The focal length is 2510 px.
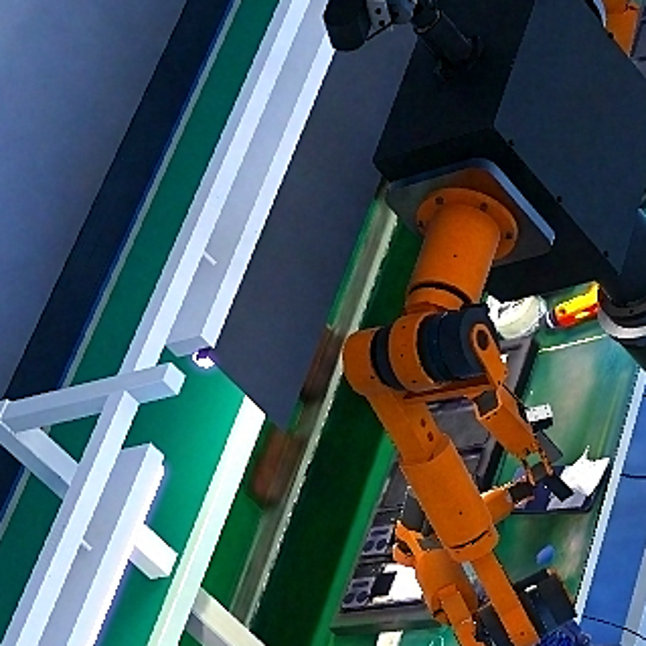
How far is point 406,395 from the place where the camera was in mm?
2821

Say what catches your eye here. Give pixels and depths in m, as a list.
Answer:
- black tray [355,626]: 3.550 m

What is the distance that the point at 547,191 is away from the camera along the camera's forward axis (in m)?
2.870

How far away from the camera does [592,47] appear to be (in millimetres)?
3001

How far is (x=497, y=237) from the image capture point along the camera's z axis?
2866 millimetres

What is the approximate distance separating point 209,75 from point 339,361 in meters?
0.502

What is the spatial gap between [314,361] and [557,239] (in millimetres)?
1185

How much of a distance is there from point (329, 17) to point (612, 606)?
5.892 feet

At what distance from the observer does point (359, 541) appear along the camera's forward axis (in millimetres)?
3715

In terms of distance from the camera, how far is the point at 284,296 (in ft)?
10.186

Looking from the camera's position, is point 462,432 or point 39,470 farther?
point 462,432

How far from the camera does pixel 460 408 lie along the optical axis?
373.8cm

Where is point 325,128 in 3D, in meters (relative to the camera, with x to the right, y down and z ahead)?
(0.003, -0.250, 3.230)

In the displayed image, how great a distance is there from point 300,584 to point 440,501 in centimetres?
91.6

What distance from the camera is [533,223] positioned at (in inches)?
112.63

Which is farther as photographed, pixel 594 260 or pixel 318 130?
pixel 318 130

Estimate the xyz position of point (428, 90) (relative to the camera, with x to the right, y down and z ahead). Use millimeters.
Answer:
(124, -273, 2946)
